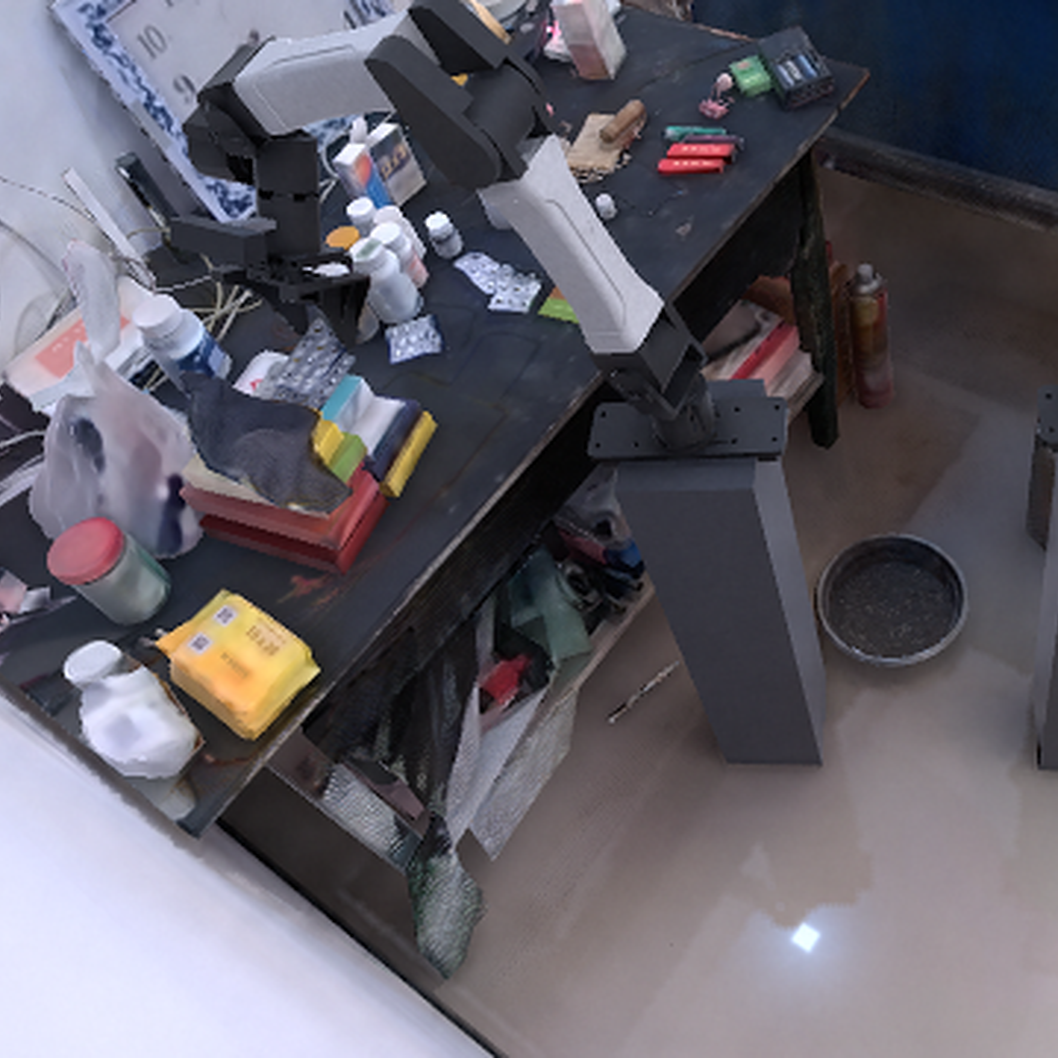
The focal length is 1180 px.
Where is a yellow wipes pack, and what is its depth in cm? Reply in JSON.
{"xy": [260, 674], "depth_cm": 108.4}
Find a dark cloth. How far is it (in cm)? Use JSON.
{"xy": [280, 448], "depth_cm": 107.5}
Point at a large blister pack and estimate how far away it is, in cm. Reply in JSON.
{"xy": [310, 362], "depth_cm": 118.9}
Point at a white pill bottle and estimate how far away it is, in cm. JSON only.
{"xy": [395, 289], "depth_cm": 132.4}
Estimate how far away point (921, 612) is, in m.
1.816
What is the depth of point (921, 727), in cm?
171.6
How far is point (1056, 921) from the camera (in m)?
1.535
